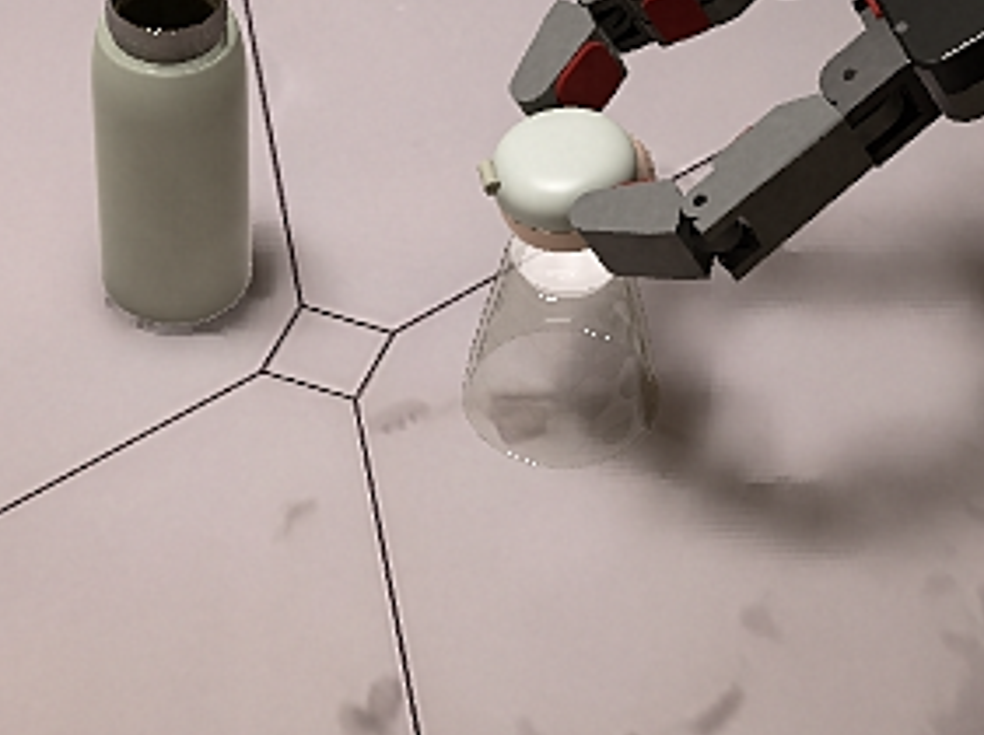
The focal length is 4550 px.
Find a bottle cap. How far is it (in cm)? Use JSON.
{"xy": [544, 141], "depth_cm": 184.1}
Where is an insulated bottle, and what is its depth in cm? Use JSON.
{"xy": [162, 8], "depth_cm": 191.3}
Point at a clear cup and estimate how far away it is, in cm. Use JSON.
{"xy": [572, 372], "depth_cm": 188.5}
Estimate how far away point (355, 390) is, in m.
1.944
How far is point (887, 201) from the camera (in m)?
2.040
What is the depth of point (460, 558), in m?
1.877
